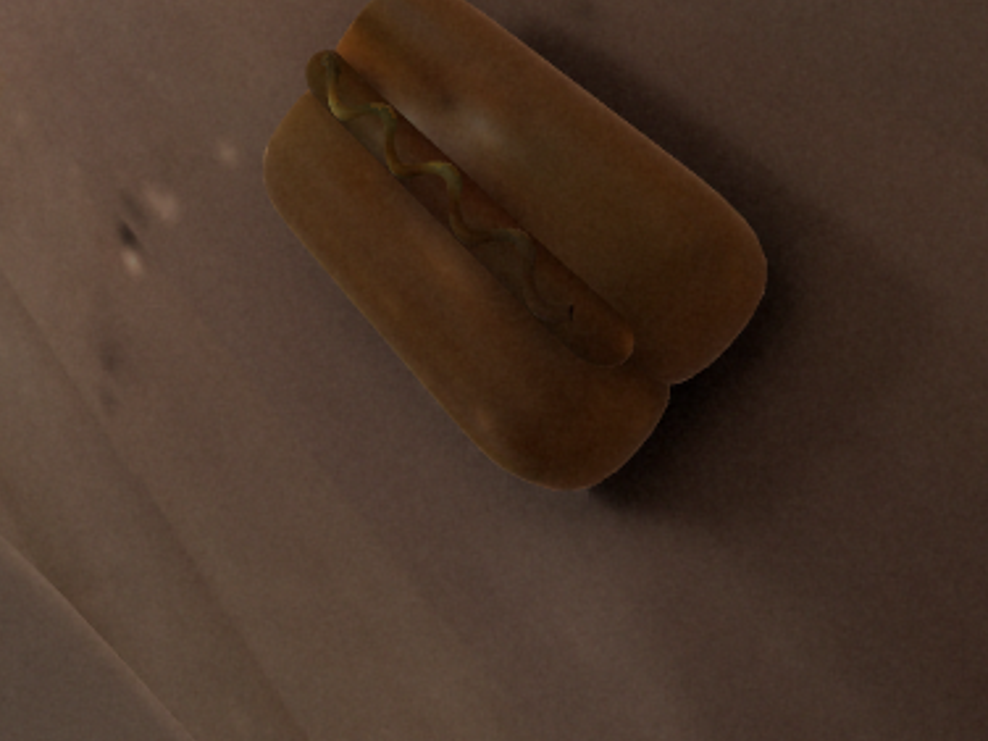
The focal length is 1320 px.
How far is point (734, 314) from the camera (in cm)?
18.2
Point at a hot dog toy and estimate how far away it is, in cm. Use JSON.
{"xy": [537, 316], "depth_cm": 18.4}
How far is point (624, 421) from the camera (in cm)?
18.5
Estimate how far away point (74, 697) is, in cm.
9.4
